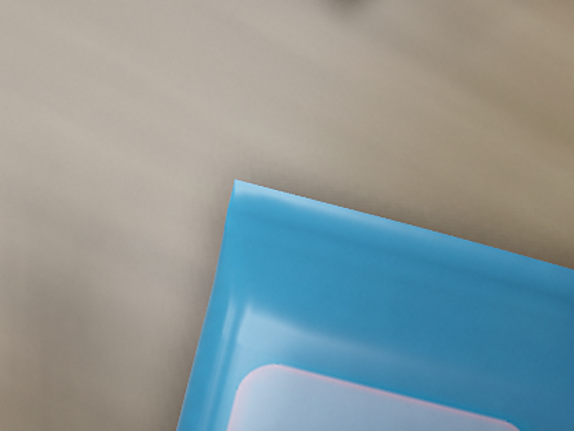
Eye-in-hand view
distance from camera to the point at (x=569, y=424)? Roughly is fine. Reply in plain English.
Estimated at 13 cm.
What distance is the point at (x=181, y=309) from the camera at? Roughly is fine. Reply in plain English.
I'd say 15 cm.
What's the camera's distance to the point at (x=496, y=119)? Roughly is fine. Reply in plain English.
15 cm from the camera.
